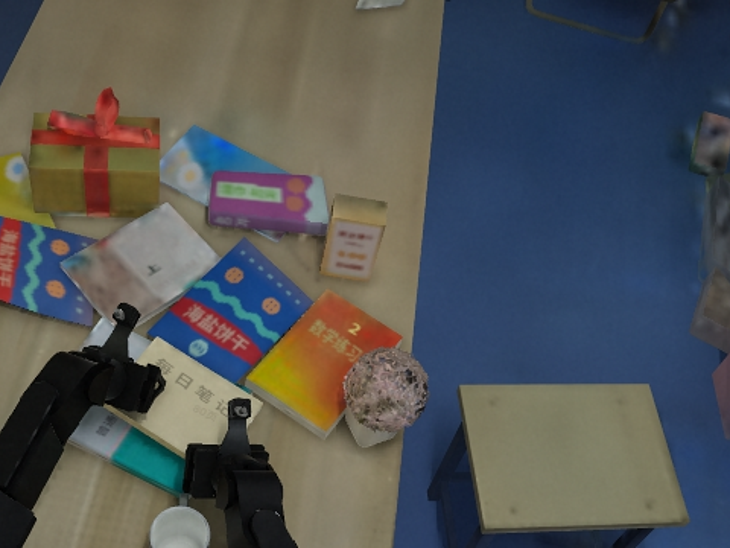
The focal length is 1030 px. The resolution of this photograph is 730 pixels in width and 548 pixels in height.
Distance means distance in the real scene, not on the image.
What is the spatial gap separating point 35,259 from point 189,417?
40.0cm

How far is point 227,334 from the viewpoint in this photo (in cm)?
164.6

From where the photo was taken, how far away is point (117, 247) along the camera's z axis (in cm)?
171.2

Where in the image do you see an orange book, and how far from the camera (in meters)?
(311, 346), 1.664 meters

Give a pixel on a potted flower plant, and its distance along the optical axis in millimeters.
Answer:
[374, 413], 1492 millimeters

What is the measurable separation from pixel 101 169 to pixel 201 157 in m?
0.250

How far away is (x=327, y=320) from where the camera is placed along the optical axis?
66.92 inches

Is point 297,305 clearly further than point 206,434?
Yes

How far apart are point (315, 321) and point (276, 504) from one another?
453 millimetres

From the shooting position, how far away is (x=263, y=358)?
1.636m

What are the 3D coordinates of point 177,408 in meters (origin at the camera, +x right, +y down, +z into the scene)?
(-0.274, 0.196, 1.506)

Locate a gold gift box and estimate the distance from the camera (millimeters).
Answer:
[70,162], 1683 millimeters

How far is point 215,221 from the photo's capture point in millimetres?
1784

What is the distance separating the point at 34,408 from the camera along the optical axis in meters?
1.266

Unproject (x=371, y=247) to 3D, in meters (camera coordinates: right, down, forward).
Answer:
(0.011, -0.044, 1.716)

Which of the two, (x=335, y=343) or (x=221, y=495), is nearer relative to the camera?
(x=221, y=495)

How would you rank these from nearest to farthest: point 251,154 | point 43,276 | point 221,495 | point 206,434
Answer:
point 221,495 → point 206,434 → point 43,276 → point 251,154

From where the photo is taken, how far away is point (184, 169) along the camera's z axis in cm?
186.8

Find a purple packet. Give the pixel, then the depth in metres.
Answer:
[280,198], 1.804 metres

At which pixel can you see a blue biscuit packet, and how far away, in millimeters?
(25, 259), 1670 millimeters

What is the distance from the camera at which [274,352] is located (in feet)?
5.399

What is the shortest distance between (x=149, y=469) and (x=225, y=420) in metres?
0.129
